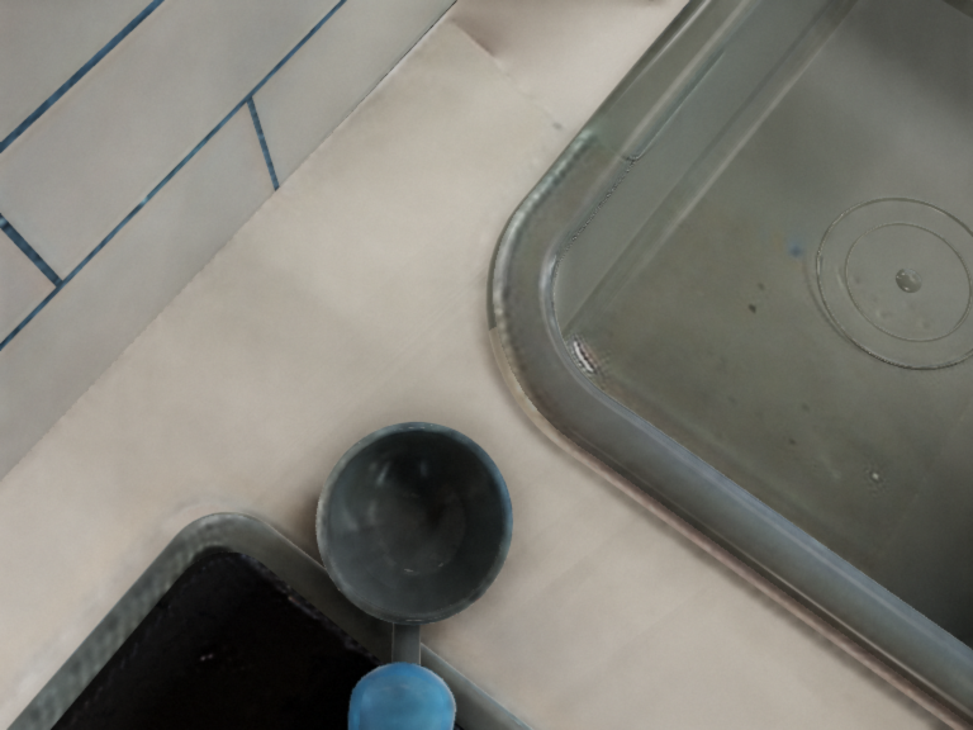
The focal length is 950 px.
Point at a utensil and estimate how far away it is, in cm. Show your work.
Pixel: (376, 508)
Endpoints: (329, 576), (497, 576)
Size in pixels = 497 - 329 = 168 px
Physical size ≈ 3.1 cm
Depth = focal length × physical size / size in pixels = 950 × 3.1 / 168 = 17.5 cm
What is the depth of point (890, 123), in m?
0.30
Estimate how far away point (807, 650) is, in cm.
19.1
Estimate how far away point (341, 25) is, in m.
0.20
